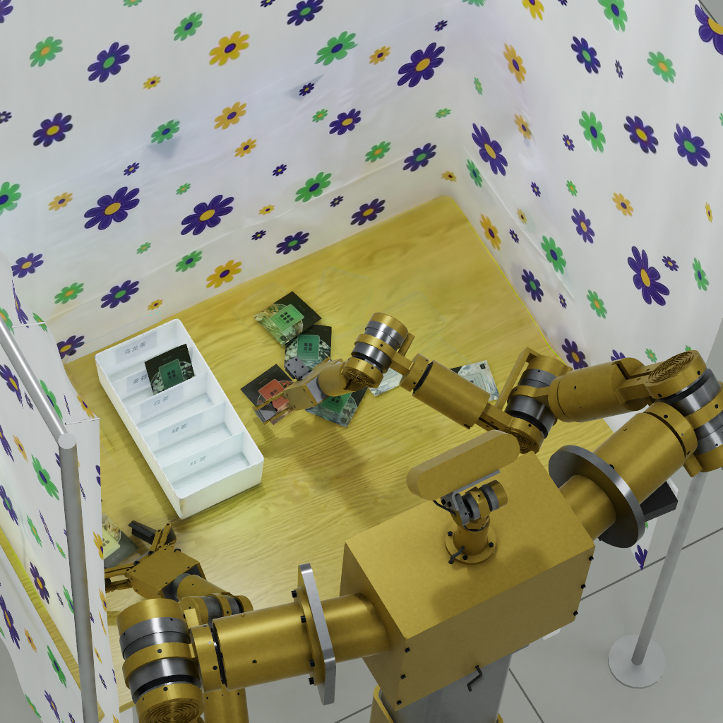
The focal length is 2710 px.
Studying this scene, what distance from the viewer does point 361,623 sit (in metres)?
3.755

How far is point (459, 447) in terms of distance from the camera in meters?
3.655

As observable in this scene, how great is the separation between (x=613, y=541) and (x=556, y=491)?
185 millimetres

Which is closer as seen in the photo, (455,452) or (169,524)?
(455,452)

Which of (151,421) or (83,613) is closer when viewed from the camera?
(83,613)

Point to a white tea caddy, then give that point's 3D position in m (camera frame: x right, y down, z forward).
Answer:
[180,421], at (-0.298, 0.098, 4.449)

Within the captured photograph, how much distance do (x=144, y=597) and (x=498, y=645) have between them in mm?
641

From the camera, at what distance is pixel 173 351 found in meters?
4.503

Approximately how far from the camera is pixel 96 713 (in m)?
3.961

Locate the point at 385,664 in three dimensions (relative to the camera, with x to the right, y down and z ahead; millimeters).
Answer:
(35, 430, 3835)

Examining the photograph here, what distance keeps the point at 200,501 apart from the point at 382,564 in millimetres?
731

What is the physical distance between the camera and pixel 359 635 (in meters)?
3.754

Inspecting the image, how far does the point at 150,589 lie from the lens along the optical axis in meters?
4.205

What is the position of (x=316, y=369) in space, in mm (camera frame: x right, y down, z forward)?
(-73, 13, 4389)

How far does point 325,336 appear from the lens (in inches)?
181.87

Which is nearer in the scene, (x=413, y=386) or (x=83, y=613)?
(x=83, y=613)

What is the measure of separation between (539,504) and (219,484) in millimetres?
764

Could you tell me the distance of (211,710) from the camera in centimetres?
400.8

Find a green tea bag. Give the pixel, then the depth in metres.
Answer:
(278, 316), 4.628 metres
